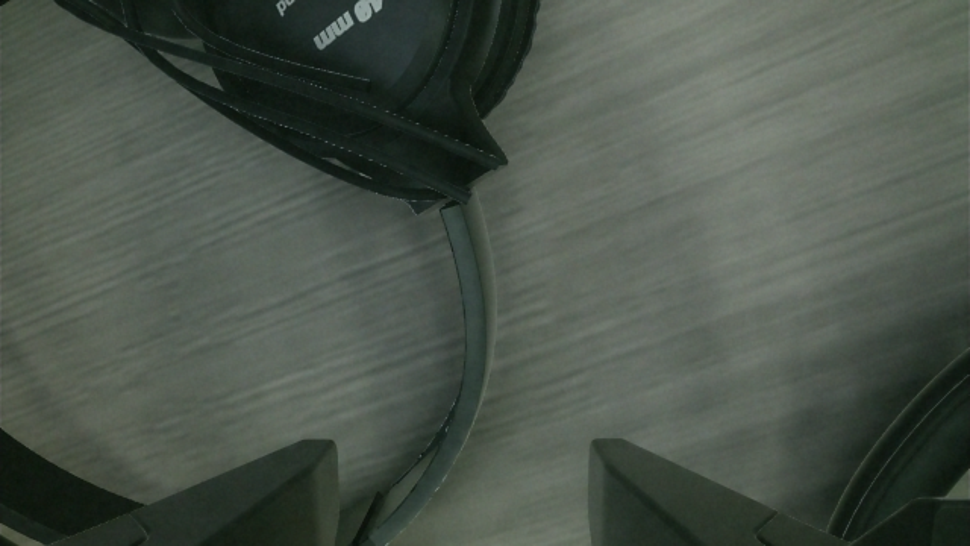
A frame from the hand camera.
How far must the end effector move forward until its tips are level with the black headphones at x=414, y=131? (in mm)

Roughly 64 millimeters ahead of the tips.

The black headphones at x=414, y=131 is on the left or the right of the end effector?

Left for the black headphones at x=414, y=131.

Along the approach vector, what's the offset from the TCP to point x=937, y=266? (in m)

0.08 meters from the fingertips.

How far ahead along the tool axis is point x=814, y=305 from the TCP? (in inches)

Close to 3 inches.

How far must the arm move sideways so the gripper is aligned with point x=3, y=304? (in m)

Should be 0.13 meters left.

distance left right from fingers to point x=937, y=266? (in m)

Something like 0.09 meters right.

